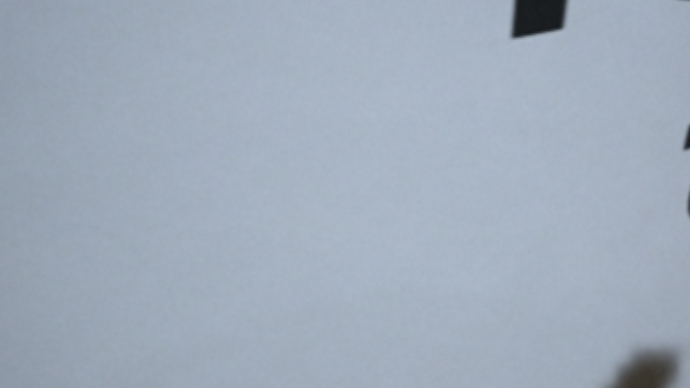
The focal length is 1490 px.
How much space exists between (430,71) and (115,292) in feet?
0.114

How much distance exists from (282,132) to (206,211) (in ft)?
0.035

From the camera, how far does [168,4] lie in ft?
0.345

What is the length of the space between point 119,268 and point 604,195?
0.044m

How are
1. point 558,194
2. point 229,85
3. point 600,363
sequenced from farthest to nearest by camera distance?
1. point 600,363
2. point 558,194
3. point 229,85

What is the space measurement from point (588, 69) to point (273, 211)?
29mm

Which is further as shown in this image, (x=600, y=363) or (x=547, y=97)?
(x=600, y=363)

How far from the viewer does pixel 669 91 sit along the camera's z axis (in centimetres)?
12.6

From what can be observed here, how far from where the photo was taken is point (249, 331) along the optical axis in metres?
0.139

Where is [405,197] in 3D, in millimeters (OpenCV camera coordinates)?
(5, 0, 128)

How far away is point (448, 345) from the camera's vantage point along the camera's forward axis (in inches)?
5.84

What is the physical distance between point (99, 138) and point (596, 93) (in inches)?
1.60

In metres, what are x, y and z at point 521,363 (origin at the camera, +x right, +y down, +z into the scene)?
(0.018, 0.018, 0.155)

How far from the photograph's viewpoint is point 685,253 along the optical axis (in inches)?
5.83

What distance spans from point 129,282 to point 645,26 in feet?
0.159

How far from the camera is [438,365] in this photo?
0.151 metres

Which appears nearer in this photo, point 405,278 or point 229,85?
point 229,85

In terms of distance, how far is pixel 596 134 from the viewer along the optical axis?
0.419ft

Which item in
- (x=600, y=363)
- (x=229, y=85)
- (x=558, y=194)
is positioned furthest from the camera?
(x=600, y=363)

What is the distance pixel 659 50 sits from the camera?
4.78 inches

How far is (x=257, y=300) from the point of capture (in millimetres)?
135

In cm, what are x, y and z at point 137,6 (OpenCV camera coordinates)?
(-1.4, -1.3, 10.5)
